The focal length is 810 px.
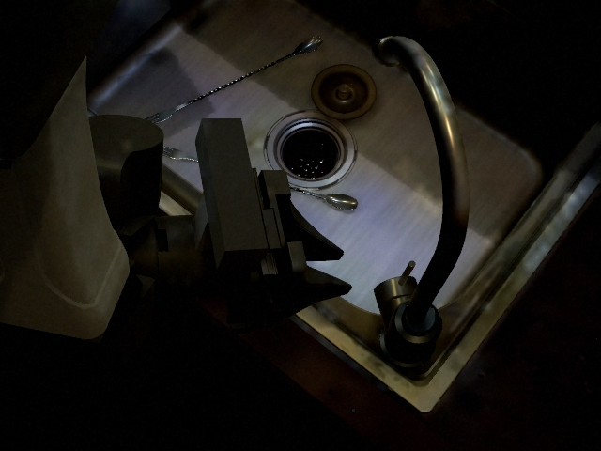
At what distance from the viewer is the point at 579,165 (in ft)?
2.582

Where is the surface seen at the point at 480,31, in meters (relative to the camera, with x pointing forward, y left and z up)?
(0.910, -0.201, 0.217)

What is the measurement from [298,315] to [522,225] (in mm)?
229

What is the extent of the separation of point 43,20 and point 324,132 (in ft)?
2.509

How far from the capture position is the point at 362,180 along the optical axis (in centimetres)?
97.0

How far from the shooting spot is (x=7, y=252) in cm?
38.0

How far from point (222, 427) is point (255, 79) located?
683mm

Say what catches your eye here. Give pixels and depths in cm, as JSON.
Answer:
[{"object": "faucet handle", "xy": [392, 287], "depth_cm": 68.1}, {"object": "silver bar spoon", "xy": [308, 47], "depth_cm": 104.9}, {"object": "faucet spout", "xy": [452, 156], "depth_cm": 47.2}, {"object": "drain stopper", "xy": [345, 98], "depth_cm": 101.1}]

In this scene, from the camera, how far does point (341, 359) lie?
27.46 inches

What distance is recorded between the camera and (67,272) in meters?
0.390

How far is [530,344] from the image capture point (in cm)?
70.6

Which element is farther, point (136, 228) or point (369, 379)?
point (369, 379)

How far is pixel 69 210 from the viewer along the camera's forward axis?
0.371 m

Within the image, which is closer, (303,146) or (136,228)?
(136,228)

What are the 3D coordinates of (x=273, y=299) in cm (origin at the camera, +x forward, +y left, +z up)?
(55.5, 1.8, -5.0)

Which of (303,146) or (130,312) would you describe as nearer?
(130,312)

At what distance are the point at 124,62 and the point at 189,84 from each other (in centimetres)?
8.6

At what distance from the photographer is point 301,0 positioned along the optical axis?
1.076 meters
